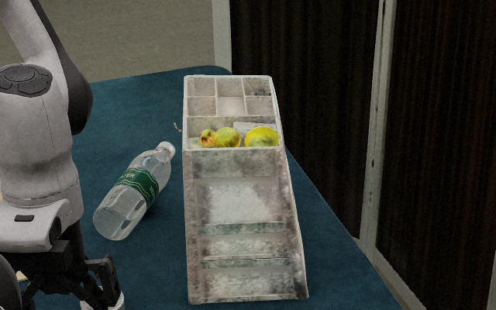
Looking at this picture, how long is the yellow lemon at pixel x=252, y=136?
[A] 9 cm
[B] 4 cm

[B]

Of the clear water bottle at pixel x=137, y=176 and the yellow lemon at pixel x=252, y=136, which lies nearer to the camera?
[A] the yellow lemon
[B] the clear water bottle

[A]

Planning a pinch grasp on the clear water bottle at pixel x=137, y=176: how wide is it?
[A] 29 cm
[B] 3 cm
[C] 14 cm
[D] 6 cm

[D]

